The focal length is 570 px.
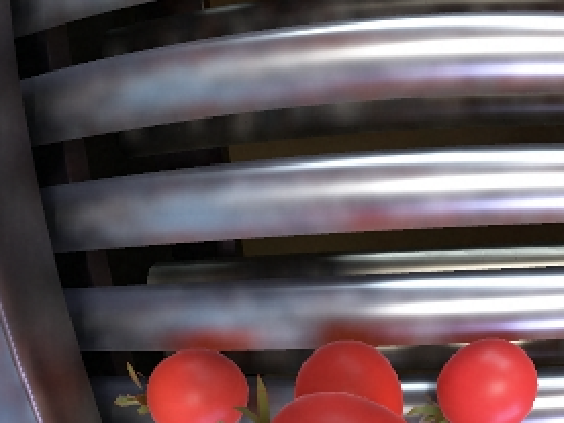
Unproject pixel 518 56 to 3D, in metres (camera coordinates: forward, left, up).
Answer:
(0.113, -0.050, 0.034)

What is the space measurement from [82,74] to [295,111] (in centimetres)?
7.7

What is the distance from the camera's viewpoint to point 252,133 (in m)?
0.198

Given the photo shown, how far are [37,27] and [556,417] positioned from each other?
6.88 inches

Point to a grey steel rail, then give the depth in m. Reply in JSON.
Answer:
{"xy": [41, 327], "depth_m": 0.133}

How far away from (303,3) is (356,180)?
83 millimetres

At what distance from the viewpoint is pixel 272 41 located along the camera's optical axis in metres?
0.125

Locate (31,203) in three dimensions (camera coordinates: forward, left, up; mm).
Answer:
(134, 62, 3)

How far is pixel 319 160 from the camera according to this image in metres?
0.135

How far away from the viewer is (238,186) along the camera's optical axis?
0.136 meters

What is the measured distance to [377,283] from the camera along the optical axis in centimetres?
14.1

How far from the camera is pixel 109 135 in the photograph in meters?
0.279

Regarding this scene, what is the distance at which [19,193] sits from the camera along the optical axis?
0.130 metres

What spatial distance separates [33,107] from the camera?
139 millimetres
